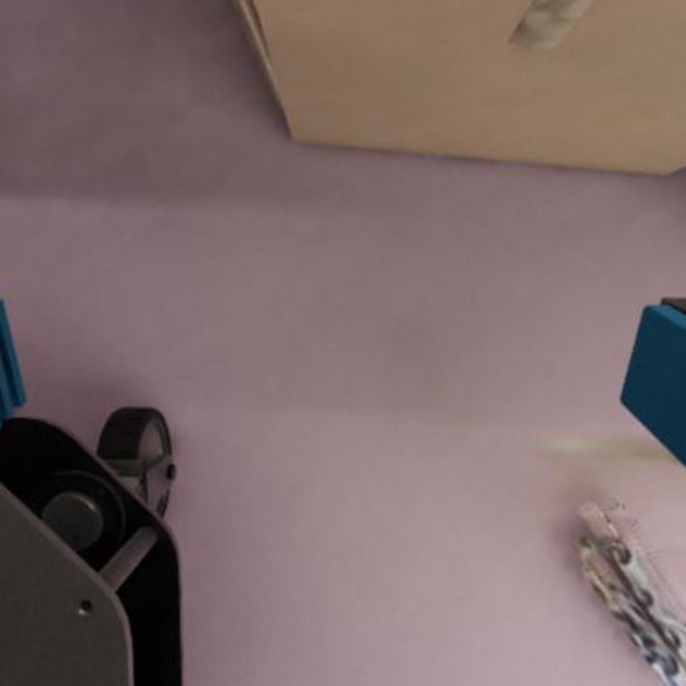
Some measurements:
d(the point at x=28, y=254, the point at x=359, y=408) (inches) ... 19.3
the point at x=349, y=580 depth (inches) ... 32.3
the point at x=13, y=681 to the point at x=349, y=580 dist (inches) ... 19.2
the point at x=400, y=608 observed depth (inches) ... 32.4
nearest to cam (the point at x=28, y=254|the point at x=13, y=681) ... point at x=13, y=681
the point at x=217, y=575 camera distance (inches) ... 32.2
